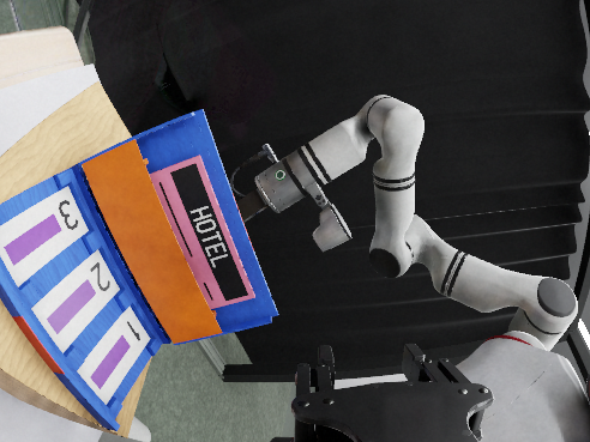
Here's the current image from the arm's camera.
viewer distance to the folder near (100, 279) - 22.6 cm
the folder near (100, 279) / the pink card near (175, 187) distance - 9.8 cm
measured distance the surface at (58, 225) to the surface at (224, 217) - 12.7 cm
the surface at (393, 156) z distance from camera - 38.0 cm
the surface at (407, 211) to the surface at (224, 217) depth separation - 20.3 cm
